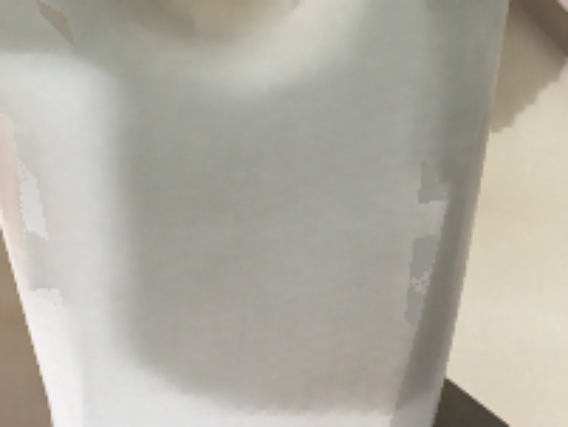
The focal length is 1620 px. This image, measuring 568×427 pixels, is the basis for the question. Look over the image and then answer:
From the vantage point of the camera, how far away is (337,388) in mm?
125

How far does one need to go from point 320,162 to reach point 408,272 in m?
0.01

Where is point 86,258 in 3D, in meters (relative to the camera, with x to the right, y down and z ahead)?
(-0.014, 0.003, 0.112)

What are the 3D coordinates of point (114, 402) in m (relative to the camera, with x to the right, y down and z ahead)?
(-0.014, 0.015, 0.129)

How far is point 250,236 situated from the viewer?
109mm

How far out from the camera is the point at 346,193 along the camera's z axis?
0.10 meters

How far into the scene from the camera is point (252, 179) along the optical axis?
0.10m

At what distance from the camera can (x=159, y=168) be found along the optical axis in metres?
0.10

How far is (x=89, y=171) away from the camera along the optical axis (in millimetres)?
104

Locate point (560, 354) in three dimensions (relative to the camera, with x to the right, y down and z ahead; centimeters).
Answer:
(3.2, 1.7, 19.2)

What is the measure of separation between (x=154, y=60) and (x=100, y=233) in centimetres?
1.8

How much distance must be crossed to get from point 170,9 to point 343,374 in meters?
0.04

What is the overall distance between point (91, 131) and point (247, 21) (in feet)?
0.04

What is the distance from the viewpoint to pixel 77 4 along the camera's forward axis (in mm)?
93

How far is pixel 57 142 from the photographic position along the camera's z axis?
0.334 feet

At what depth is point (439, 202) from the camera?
0.10m
